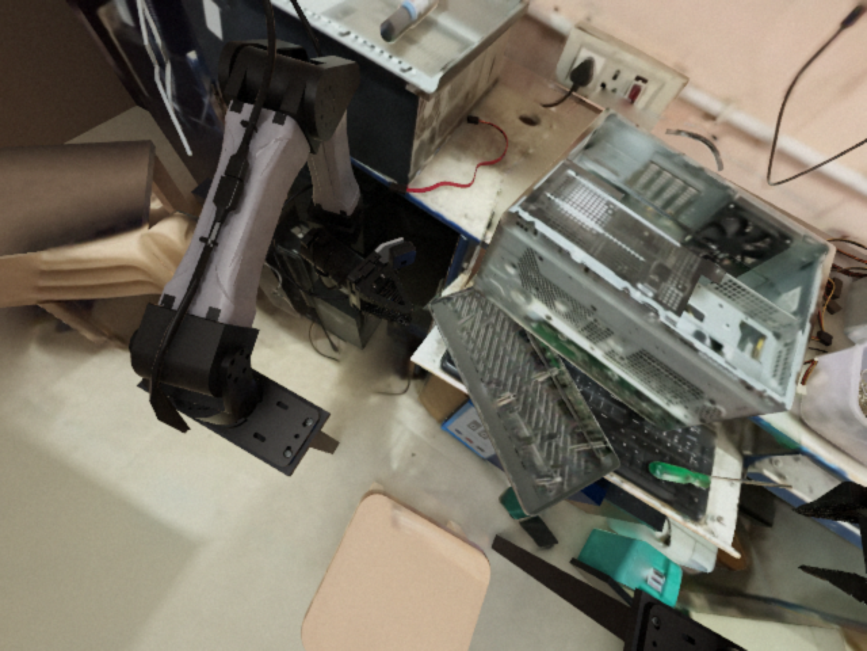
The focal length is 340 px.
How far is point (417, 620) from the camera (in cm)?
62.5
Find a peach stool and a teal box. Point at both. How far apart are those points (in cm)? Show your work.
Peach stool: at (379, 601), depth ≈ 62.8 cm
Teal box: at (653, 573), depth ≈ 88.9 cm
Offset in the image plane ≈ 68.8 cm
Depth offset = 88.9 - 62.8 = 26.1 cm
Total distance = sqrt(offset in the image plane^2 + depth offset^2) = sqrt(68.8^2 + 26.1^2) = 73.6 cm
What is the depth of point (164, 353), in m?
0.28
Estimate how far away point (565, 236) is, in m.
0.38
